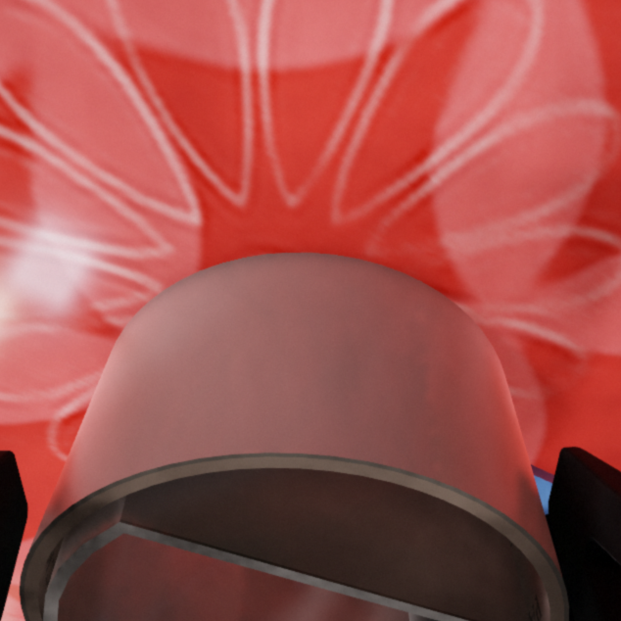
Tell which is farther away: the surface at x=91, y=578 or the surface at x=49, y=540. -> the surface at x=91, y=578
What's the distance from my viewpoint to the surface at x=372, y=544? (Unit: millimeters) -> ~103 mm
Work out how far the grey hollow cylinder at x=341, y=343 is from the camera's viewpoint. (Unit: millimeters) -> ~99 mm
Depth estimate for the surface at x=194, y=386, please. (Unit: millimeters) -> ~95 mm
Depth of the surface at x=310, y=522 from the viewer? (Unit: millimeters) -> ~101 mm
